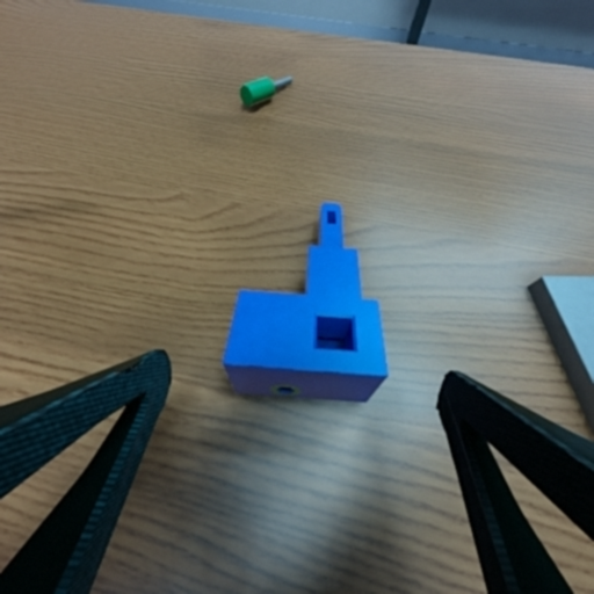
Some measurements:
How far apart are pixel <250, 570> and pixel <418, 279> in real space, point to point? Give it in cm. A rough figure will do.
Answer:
Around 16 centimeters, point to point.
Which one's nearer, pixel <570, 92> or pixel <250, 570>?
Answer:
It's pixel <250, 570>.
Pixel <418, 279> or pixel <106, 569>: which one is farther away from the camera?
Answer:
I'd go with pixel <418, 279>.
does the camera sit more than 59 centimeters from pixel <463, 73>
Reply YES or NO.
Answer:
NO
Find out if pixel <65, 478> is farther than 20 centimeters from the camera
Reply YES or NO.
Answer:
NO
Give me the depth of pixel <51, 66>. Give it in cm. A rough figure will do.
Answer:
26 centimeters or so.
